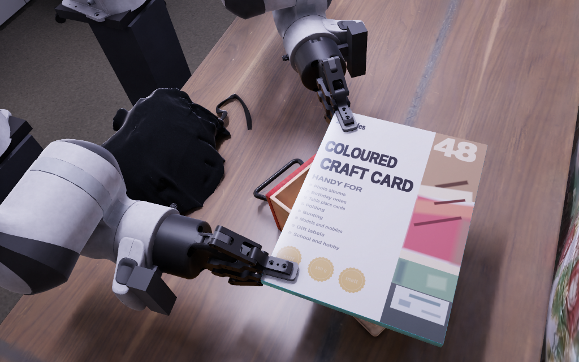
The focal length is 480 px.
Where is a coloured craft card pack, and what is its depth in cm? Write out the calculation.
Position in the image: (403, 245)
Endpoints: (301, 188), (465, 246)
Span in pixels = √((465 − 301)² + (246 − 188)²) = 174 px
True span ≈ 21.4 cm
Distance from the camera = focal length × true span ÷ span in pixels = 480 × 21.4 ÷ 174 = 59.0 cm
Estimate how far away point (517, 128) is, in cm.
83.7
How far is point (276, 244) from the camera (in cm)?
59.0
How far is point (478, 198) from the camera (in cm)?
76.5
